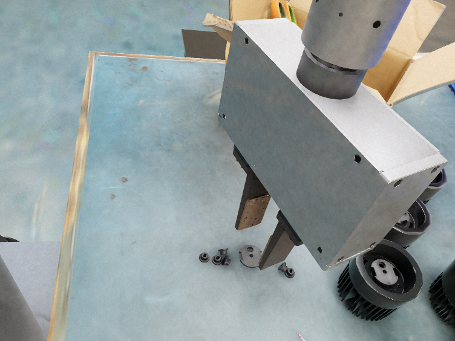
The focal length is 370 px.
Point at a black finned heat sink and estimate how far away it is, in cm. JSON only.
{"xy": [385, 300], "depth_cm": 29.4}
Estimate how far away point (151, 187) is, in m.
0.387
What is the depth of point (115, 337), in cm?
28.2
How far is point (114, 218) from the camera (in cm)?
35.3
